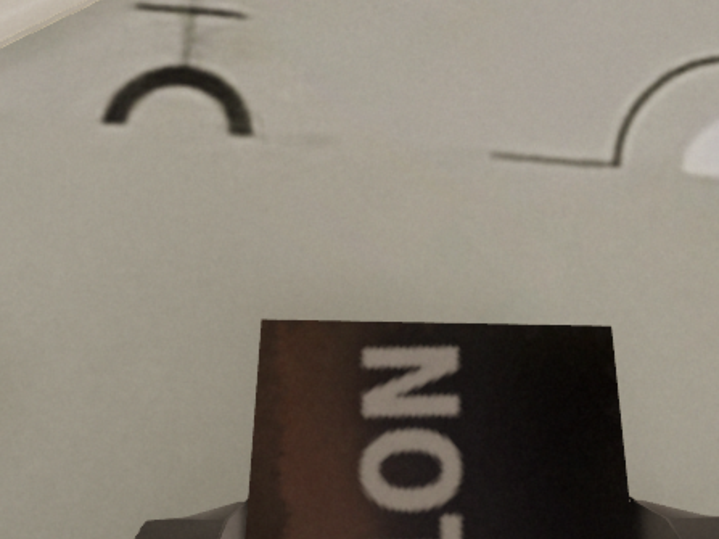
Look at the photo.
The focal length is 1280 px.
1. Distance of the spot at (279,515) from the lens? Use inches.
8.7
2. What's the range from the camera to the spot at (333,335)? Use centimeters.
22.9
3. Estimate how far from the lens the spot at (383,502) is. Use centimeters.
22.2
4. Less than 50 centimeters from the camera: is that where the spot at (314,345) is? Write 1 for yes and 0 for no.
1
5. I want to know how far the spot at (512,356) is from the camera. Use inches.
8.9
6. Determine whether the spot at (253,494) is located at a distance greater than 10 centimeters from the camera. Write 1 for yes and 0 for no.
1
